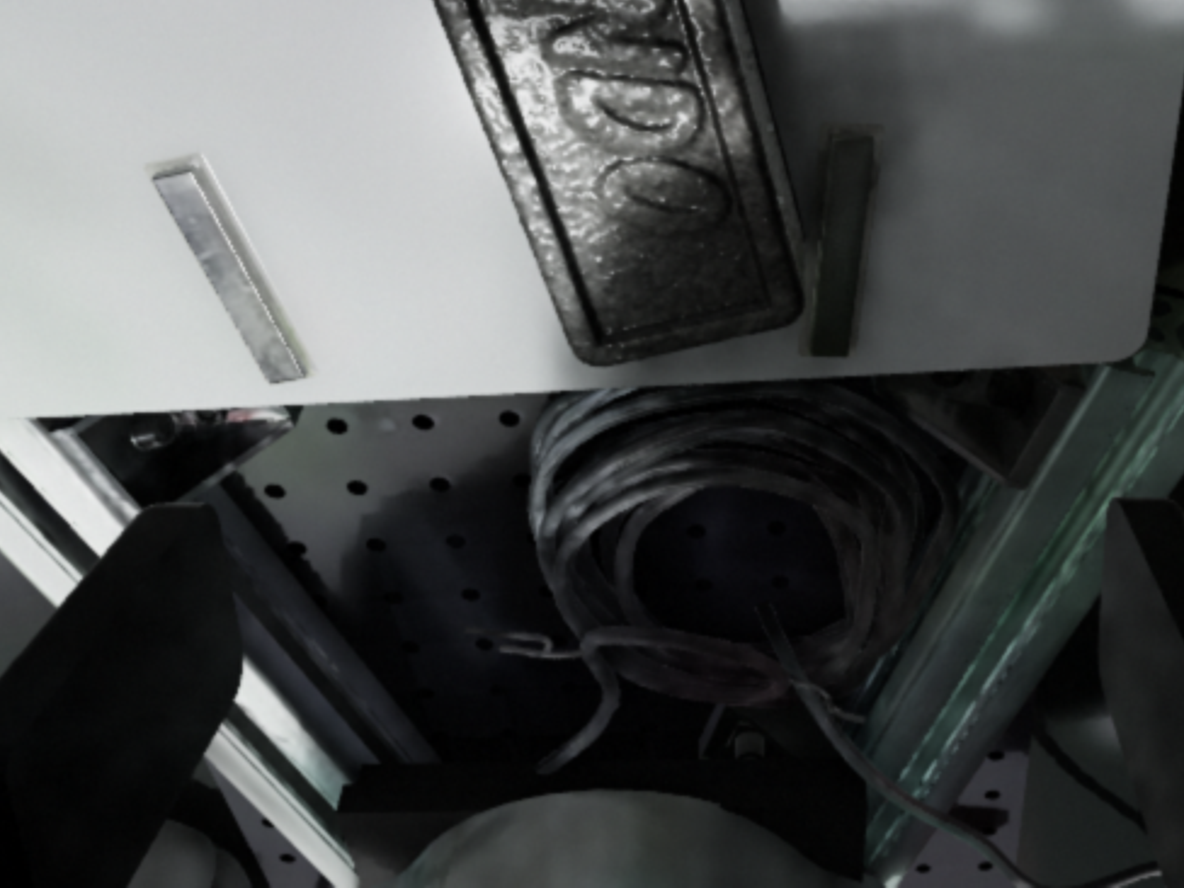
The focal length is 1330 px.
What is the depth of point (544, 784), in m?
0.43
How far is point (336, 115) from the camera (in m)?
0.28
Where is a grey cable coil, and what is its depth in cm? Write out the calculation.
Pixel: (632, 636)
Endpoints: (531, 482), (916, 612)
Size in pixels = sqrt((916 - 531)^2 + (612 - 482)^2) = 406 px
Real size ≈ 12.5 cm
Distance = focal length * real size / size in pixels = 1330 * 12.5 / 406 = 40.9 cm
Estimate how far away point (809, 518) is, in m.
0.41
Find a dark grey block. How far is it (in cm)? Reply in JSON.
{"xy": [598, 134], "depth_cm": 24.9}
